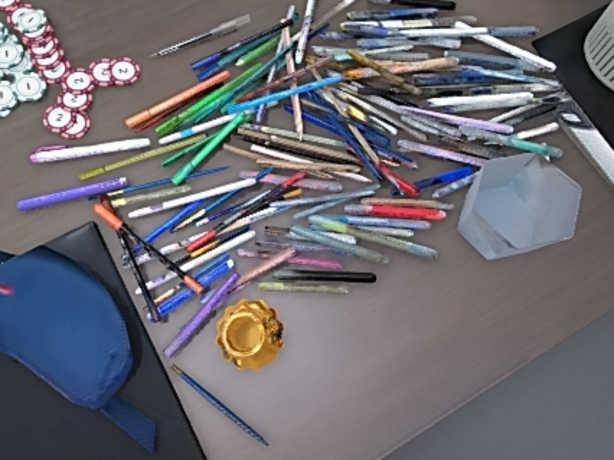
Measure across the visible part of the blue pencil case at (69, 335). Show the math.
Real size ≈ 11.5 cm
Edge pixels: (44, 381), (99, 284)
Apparent size = √((99 - 44)² + (381 - 284)²) = 112 px
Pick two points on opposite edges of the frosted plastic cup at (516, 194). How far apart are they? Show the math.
Real size ≈ 10.4 cm
Edge pixels: (508, 157), (529, 250)
Apparent size = √((529 - 508)² + (250 - 157)²) = 95 px
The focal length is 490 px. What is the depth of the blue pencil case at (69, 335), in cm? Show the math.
Distance from the camera = focal length · real size / apparent size = 490 · 11.5 / 112 = 50.3 cm
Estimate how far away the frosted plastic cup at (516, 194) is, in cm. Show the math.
Distance from the camera = focal length · real size / apparent size = 490 · 10.4 / 95 = 53.6 cm
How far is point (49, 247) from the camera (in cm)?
55.5
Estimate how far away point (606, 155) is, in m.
0.61
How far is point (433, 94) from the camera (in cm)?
62.2
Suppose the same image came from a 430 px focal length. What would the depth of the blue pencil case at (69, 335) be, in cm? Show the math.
Distance from the camera = focal length · real size / apparent size = 430 · 11.5 / 112 = 44.2 cm
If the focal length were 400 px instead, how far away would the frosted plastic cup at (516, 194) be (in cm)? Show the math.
Distance from the camera = focal length · real size / apparent size = 400 · 10.4 / 95 = 43.8 cm
